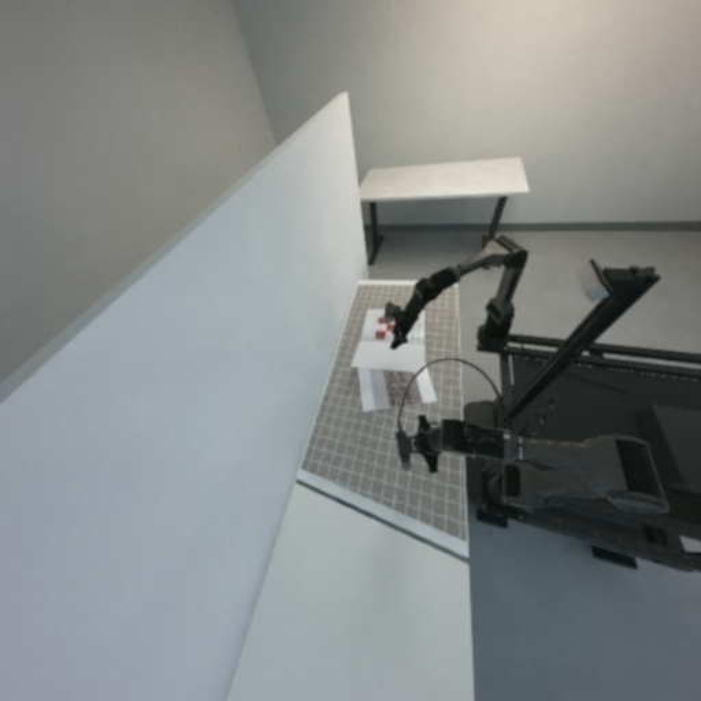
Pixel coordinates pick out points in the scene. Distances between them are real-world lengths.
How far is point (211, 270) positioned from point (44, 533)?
0.39 m

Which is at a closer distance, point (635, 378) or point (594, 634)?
point (635, 378)

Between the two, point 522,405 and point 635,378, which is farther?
point 635,378

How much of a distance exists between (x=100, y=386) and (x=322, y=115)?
3.260 feet

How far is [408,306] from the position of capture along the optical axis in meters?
0.79

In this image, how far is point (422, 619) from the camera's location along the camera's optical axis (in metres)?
0.60

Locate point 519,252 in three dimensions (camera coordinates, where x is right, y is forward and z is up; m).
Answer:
(0.475, 0.674, 0.275)

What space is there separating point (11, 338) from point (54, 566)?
1.64 m

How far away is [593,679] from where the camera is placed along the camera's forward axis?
0.94 metres

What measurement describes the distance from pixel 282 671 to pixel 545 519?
2.596 ft

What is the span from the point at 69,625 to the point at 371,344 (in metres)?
0.99

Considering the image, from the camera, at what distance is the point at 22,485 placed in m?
0.24

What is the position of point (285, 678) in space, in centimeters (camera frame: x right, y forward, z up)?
(-15.8, 58.2, -79.5)

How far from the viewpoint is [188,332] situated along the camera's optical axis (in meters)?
0.40

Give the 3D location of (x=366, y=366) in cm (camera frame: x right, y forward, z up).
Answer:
(6.4, 98.1, -6.4)

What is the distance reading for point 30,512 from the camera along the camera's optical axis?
24.7 cm

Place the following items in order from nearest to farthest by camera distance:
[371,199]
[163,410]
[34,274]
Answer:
[163,410]
[34,274]
[371,199]

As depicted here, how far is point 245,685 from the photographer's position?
58.5 centimetres

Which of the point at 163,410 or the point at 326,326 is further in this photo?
the point at 326,326

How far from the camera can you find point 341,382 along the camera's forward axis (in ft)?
3.43

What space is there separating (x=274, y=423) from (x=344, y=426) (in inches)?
12.70

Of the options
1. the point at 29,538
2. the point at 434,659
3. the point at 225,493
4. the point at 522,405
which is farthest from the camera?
the point at 522,405

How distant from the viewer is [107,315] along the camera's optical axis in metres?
0.29
